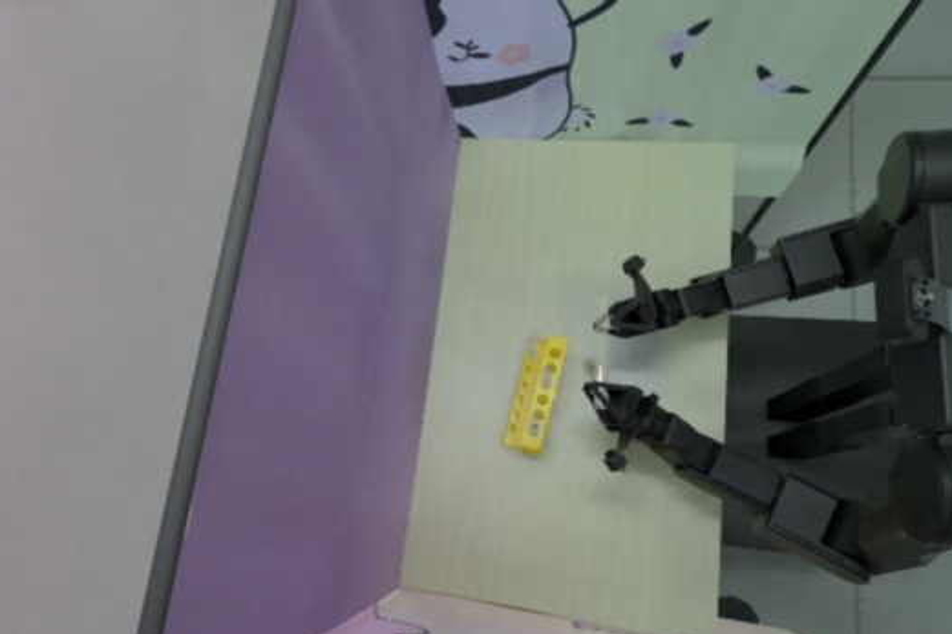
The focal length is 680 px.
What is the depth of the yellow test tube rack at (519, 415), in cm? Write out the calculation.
Real span ≈ 24.5 cm
Edges: (521, 451), (549, 336)
Span in the image = √((549 - 521)² + (451 - 336)²) = 118 px
Distance from the camera = focal length × real span / span in the image = 680 × 24.5 / 118 = 141.2 cm
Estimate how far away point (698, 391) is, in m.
1.371
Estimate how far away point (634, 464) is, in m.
1.363
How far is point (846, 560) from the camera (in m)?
1.050
